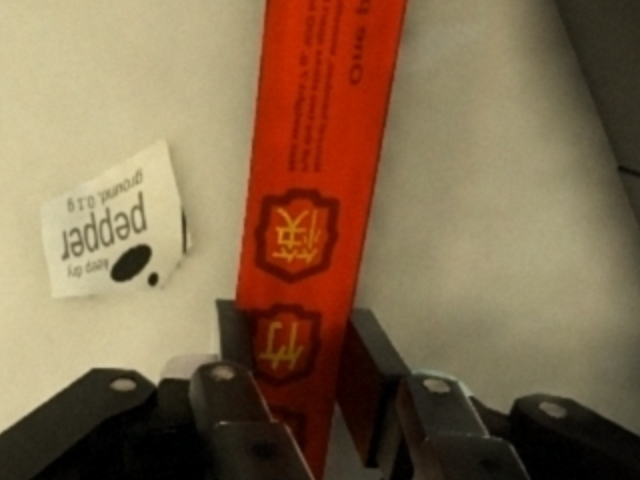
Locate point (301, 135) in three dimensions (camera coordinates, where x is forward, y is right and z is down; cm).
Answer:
(15.3, -0.6, -2.1)

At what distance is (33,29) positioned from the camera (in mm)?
167

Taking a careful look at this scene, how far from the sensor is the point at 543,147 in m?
0.20

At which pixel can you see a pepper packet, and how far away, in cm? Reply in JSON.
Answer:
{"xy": [117, 241], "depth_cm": 18.4}

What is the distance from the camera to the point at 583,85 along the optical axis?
7.86 inches

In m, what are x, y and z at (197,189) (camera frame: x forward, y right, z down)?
(0.187, -0.034, -0.013)

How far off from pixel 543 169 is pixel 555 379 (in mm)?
63

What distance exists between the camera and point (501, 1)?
18.9 centimetres

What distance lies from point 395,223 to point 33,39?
0.11 m

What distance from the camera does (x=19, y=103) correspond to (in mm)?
171

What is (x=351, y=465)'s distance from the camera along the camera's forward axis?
0.22 metres

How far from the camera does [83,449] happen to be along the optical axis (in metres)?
0.10

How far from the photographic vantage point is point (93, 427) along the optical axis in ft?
0.34
